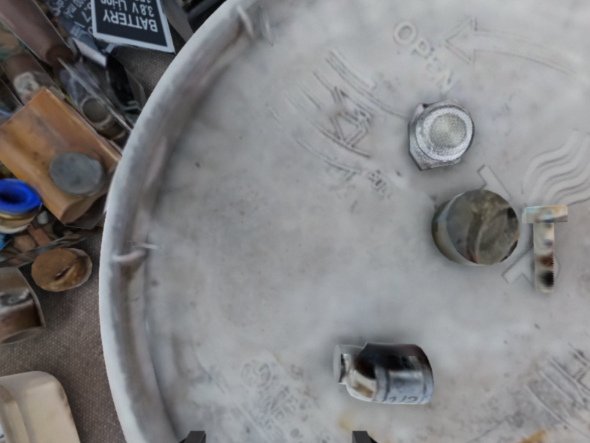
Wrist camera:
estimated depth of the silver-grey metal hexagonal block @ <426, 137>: 15.8 cm
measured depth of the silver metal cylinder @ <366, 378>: 12.4 cm
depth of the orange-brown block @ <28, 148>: 14.5 cm
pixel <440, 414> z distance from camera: 14.9 cm
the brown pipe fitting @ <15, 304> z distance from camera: 14.8 cm
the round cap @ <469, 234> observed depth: 14.5 cm
